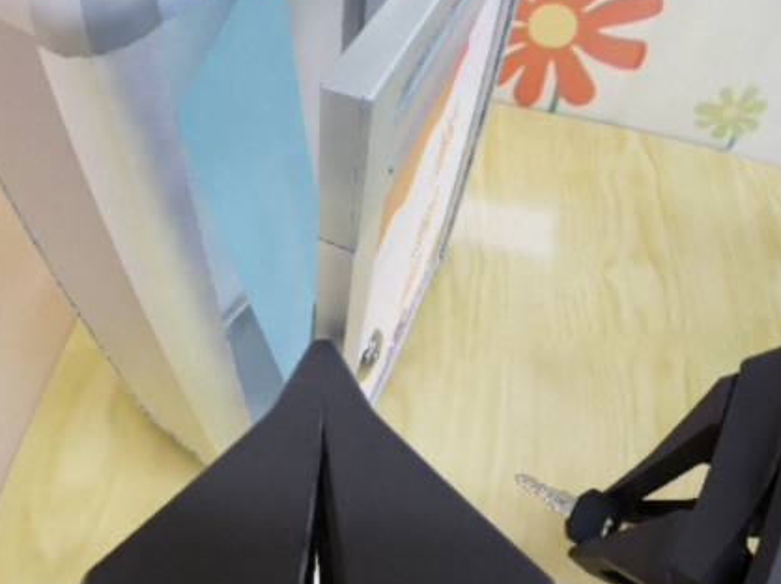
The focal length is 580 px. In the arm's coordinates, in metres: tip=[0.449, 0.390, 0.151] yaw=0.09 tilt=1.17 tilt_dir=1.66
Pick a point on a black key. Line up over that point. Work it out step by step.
Black key: at (583, 510)
Spot straight below the gripper: (313, 516)
Offset right in the picture ≈ 0.092 m
Offset up in the picture ≈ -0.021 m
Picture right, in the arm's axes = (cos(yaw), sin(yaw)) = (cos(0.09), sin(0.09)) = (0.996, 0.090)
Picture up, in the arm's axes = (-sin(yaw), cos(yaw)) = (-0.090, 0.996)
Move = offset right · picture right + offset up · picture up = 0.092 · (0.996, 0.090) + (-0.021) · (-0.090, 0.996) = (0.094, -0.013) m
Goal = tip + move = (0.449, 0.390) + (0.094, -0.013) = (0.543, 0.377) m
Length of the move = √(0.094² + (-0.013)²) = 0.095 m
Lined up already (within 0.02 m)? 0.095 ≥ 0.02, so no
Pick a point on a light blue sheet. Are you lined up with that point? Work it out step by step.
Light blue sheet: at (277, 258)
Spot straight below the gripper: (313, 516)
Offset right in the picture ≈ -0.018 m
Offset up in the picture ≈ 0.087 m
Picture right, in the arm's axes = (cos(yaw), sin(yaw)) = (cos(0.09), sin(0.09)) = (0.996, 0.090)
Picture up, in the arm's axes = (-sin(yaw), cos(yaw)) = (-0.090, 0.996)
Move = offset right · picture right + offset up · picture up = -0.018 · (0.996, 0.090) + 0.087 · (-0.090, 0.996) = (-0.026, 0.085) m
Goal = tip + move = (0.449, 0.390) + (-0.026, 0.085) = (0.423, 0.475) m
Length of the move = √((-0.026)² + 0.085²) = 0.089 m
Lined up (within 0.02 m)? 0.089 ≥ 0.02, so no
